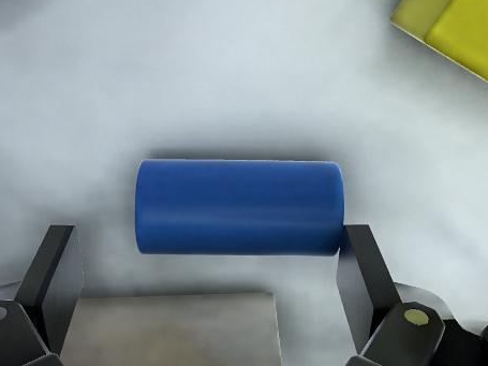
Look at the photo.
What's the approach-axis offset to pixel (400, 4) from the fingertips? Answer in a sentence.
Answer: Moving straight along its axis, the tool tip reaches the level of pixel (400, 4) after 1.4 cm.
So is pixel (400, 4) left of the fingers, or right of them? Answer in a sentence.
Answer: For alignment with pixel (400, 4), the direction of travel is right.
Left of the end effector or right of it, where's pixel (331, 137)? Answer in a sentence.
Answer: To bring the tool in line with pixel (331, 137), nudge it right.
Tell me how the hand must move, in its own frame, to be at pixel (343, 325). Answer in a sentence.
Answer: For the jaws to reach pixel (343, 325), they need to travel 5.2 cm to the right, 5.6 cm down and 2.0 cm forward.
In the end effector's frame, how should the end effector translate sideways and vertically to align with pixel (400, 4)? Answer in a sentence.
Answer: In the gripper's frame, pointing the fingers straight at pixel (400, 4) calls for a shift of 5.3 cm to the right and 6.6 cm up.
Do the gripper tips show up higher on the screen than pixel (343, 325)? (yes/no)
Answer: Yes.
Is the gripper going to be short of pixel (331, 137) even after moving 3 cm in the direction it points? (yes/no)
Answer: No.
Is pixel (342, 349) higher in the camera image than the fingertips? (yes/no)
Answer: No.
